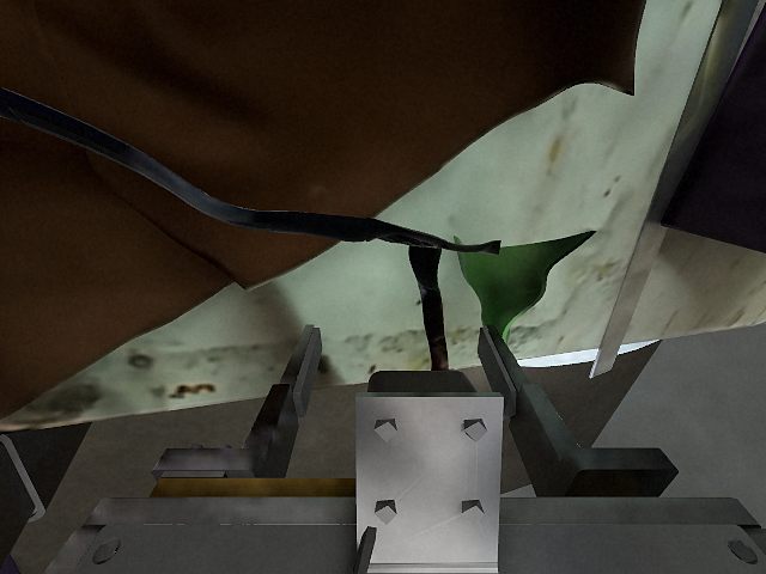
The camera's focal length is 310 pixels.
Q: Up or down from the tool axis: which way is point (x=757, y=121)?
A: For pointing at point (x=757, y=121), the required vertical shift in the gripper's frame is up.
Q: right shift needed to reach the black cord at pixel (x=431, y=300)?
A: yes
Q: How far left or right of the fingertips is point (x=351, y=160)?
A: Lining my fingers up with point (x=351, y=160) takes a sideways move of 0.023m left.
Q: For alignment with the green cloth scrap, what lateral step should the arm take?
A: Compared with the fingertips, the green cloth scrap sits off to the side by 0.062m right.
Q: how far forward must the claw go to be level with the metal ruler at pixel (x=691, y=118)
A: Only counting the approach direction, the metal ruler is forward of the fingertip plane by 0.136m.
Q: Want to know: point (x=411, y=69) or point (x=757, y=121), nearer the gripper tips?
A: Of point (x=411, y=69) and point (x=757, y=121), the manipulator's fingertips sit nearer to point (x=411, y=69).
